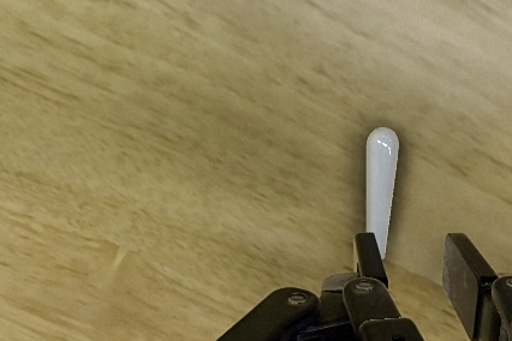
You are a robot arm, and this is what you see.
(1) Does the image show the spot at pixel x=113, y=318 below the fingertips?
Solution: yes
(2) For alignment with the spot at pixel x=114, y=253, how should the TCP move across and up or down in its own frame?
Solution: left 129 mm, down 21 mm
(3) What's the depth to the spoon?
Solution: 191 mm
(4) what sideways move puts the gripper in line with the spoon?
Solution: left 9 mm
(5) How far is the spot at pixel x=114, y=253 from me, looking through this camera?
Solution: 221 mm
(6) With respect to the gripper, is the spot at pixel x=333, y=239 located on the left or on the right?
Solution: left
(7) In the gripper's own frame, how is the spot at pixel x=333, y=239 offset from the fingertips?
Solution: left 26 mm, down 14 mm, forward 47 mm
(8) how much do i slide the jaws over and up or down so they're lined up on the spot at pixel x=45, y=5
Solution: left 141 mm, up 87 mm
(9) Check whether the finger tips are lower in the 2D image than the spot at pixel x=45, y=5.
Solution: yes
